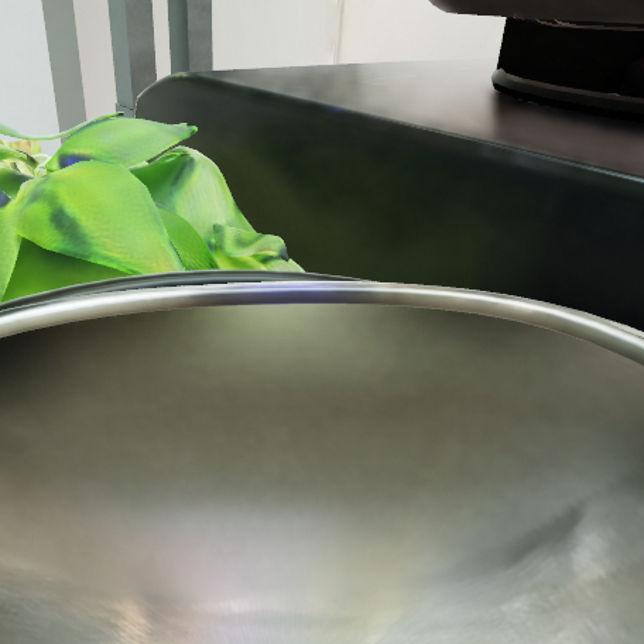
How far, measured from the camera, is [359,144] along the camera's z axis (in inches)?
7.08

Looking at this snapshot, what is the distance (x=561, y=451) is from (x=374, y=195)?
9.2 cm

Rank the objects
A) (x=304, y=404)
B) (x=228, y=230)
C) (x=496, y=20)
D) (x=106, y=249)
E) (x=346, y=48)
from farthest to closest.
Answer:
(x=346, y=48) → (x=496, y=20) → (x=228, y=230) → (x=106, y=249) → (x=304, y=404)

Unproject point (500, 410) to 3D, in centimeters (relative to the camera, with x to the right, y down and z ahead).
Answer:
(3.6, 1.8, 12.6)

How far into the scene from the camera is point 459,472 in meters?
0.13

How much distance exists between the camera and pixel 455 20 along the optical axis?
1.11m

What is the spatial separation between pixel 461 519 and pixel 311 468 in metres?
0.03

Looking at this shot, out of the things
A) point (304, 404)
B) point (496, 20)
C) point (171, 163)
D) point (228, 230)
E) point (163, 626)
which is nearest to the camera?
point (163, 626)

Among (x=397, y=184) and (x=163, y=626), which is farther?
(x=397, y=184)

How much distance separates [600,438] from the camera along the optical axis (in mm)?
114

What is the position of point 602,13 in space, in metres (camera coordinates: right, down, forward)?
(0.066, -0.073, 0.152)

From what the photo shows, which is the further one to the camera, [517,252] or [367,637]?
[517,252]

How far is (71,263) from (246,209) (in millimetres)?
79

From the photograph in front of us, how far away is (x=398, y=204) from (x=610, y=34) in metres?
0.13

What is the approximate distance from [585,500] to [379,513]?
0.129 feet

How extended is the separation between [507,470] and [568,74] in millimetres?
184

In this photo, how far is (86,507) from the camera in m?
0.11

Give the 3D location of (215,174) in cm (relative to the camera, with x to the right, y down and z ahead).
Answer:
(-3.9, -5.4, 22.0)

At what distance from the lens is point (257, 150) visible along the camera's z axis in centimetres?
22.1

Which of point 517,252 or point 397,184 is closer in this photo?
point 517,252

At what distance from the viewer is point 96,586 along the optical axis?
0.346 feet

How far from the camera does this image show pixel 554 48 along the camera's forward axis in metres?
0.24

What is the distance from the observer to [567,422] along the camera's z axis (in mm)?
118
